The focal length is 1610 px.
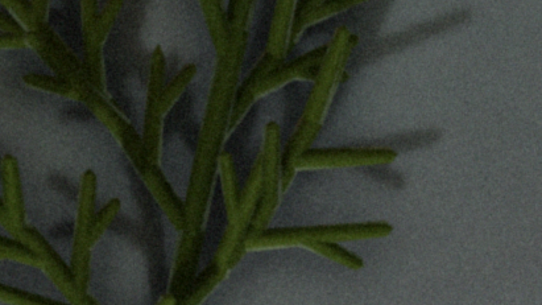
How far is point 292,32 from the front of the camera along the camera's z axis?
173mm

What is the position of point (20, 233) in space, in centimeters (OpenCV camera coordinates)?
(-2.5, 0.8, 16.2)

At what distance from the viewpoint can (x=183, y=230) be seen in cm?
17.1

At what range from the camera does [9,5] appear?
173 mm

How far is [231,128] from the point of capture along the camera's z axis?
0.171 meters

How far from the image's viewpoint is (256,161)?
0.166m

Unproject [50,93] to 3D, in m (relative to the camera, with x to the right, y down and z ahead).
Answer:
(-0.023, -0.006, 0.171)

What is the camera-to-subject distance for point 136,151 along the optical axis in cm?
17.1

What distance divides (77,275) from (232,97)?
2.5 centimetres

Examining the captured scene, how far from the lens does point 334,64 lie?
0.540 feet

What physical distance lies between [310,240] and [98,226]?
22mm

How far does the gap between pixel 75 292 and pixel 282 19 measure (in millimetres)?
36

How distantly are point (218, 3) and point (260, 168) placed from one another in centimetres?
1.8

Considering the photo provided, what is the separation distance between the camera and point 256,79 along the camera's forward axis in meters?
0.172

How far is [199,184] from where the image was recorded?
0.170 meters

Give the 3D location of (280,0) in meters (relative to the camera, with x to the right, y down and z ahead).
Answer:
(0.001, -0.016, 0.171)
